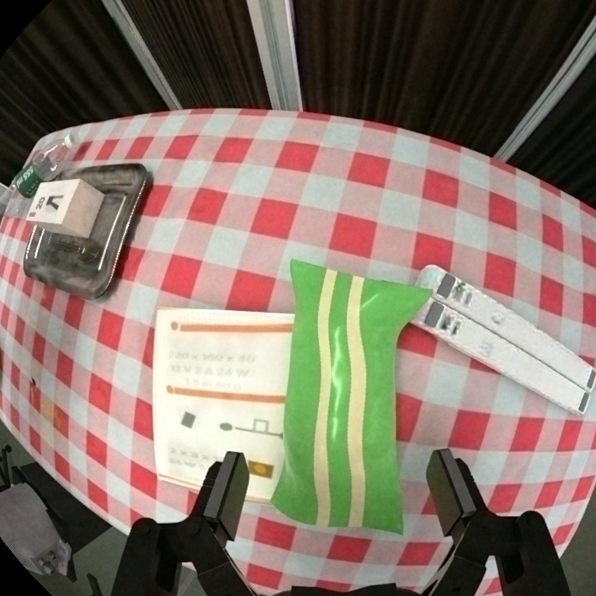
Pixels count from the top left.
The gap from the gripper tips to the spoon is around 37.1 cm.
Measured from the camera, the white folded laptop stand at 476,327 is 22.8 cm away.
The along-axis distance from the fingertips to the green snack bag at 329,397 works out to 4.8 cm.
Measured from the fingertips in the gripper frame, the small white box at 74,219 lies 31.7 cm to the left, 12.8 cm up and 16.4 cm forward.
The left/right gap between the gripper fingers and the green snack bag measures 0.4 cm to the left.
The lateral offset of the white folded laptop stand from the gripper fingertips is 12.9 cm to the right.
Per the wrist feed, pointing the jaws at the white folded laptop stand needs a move up.
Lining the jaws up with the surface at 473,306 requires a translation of 12.7 cm to the right and 2.9 cm up.
